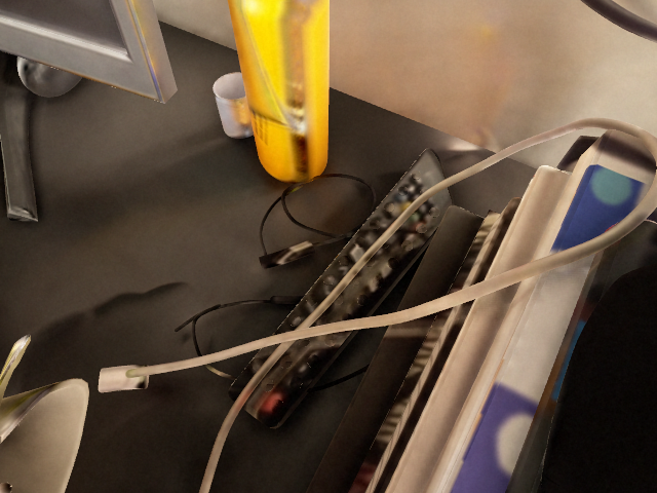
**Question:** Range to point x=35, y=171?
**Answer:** Around 27.9 cm

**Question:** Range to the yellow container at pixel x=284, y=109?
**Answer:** Around 20.2 cm

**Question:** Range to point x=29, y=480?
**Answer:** Around 11.3 cm

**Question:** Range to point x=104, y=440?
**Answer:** Around 20.5 cm

